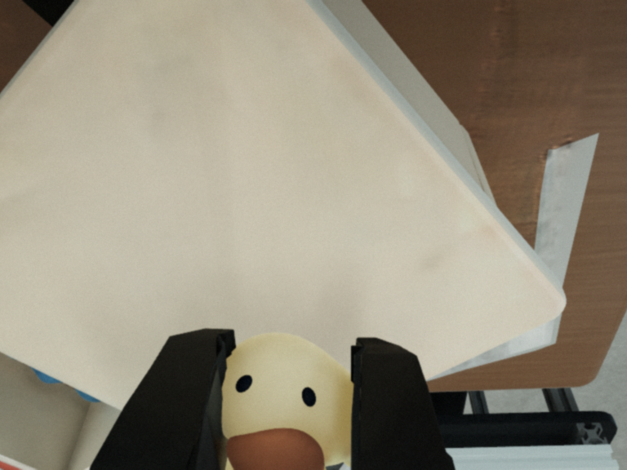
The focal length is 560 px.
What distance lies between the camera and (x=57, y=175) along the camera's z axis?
0.136 meters

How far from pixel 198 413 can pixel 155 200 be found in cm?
6.4

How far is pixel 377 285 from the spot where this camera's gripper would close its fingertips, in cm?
4.6

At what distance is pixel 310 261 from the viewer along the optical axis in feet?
0.504

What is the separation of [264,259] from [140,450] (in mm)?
72

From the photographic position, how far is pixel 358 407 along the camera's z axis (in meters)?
0.096

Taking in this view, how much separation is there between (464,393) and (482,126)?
536 mm

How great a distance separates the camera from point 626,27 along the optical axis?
0.210 meters

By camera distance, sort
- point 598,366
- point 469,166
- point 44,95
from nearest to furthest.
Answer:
point 44,95
point 469,166
point 598,366

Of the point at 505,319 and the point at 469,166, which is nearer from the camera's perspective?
the point at 505,319

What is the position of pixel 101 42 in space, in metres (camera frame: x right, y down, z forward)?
(-0.043, -0.039, 0.114)

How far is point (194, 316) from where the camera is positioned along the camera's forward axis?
16.9cm

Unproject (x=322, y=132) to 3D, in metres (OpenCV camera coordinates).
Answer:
(0.002, -0.023, 0.127)

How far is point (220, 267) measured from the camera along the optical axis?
0.156m

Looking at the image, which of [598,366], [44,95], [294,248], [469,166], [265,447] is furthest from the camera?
[598,366]

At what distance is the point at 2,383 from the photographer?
277 mm

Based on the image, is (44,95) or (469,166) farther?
(469,166)

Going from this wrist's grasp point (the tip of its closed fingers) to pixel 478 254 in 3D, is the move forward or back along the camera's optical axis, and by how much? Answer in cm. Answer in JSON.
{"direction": "forward", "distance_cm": 2.9}

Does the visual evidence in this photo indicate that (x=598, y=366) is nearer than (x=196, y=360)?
No

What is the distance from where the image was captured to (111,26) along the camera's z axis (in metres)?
0.112

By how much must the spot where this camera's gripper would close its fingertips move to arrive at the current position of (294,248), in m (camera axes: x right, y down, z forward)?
(-0.001, -0.025, 0.029)

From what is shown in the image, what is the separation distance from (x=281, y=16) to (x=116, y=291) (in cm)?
9.4

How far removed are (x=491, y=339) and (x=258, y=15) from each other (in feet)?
0.395

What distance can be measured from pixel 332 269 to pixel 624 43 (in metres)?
0.154

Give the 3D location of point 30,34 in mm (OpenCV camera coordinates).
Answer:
(-108, -76, 217)

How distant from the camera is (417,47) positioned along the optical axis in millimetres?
217

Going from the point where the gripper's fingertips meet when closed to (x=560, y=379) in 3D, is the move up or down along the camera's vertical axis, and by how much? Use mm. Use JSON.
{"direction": "down", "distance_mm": 66}
